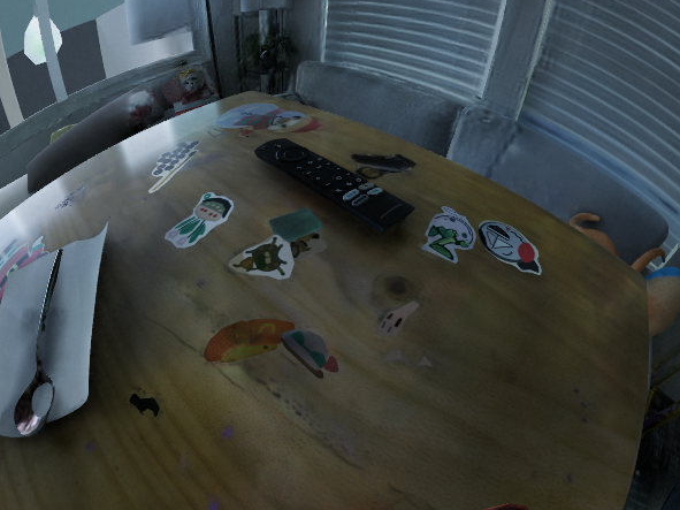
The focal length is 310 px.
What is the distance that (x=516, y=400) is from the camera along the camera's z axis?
13.6 cm

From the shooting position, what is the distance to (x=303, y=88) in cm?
140.3

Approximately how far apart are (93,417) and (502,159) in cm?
115.7

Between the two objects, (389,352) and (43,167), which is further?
(43,167)

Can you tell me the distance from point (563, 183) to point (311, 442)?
1.069 metres

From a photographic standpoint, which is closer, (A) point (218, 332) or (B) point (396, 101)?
(A) point (218, 332)

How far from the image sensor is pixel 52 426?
0.335 ft

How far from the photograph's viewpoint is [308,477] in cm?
11.1

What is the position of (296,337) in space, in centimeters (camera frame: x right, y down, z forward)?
(-2.3, 4.4, 16.0)

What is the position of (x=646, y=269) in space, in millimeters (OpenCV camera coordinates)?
(1196, 49, 790)

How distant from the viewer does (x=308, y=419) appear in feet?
0.427

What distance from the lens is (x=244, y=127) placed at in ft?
1.129

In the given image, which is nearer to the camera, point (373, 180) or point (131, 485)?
point (131, 485)

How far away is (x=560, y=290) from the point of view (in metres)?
0.191

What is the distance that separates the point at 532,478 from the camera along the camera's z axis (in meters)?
0.105

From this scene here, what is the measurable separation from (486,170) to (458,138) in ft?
0.520

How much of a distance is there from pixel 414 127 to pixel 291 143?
98.9cm
